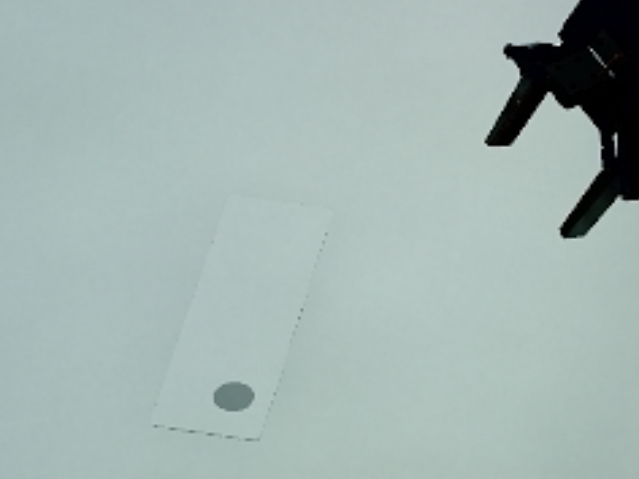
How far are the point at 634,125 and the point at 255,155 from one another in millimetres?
1149

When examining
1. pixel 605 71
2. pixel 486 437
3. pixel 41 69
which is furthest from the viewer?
pixel 41 69

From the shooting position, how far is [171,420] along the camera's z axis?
137.19 inches

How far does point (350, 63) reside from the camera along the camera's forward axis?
381.7cm

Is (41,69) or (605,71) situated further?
(41,69)

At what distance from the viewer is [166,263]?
3.627 meters

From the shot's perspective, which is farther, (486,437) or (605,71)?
(486,437)

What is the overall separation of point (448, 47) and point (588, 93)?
1.234 meters

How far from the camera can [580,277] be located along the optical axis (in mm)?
3602

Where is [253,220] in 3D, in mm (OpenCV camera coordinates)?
(-59, -17, 3663)

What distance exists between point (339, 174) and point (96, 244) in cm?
23.1

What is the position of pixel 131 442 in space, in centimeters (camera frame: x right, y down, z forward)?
(-15.7, 17.0, 346.9)

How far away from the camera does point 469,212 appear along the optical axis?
144.33 inches

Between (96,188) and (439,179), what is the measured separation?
0.306m

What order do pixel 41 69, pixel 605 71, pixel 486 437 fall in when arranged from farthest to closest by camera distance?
pixel 41 69 → pixel 486 437 → pixel 605 71

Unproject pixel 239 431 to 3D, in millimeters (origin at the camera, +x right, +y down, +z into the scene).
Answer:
(-67, 161, 3473)

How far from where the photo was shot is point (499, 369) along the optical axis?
3.522 m

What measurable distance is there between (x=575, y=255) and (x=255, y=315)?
0.287 metres

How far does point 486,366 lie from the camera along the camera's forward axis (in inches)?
138.77

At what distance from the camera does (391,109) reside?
3.769 meters

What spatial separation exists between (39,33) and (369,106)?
325 mm

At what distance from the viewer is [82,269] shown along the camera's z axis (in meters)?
3.624
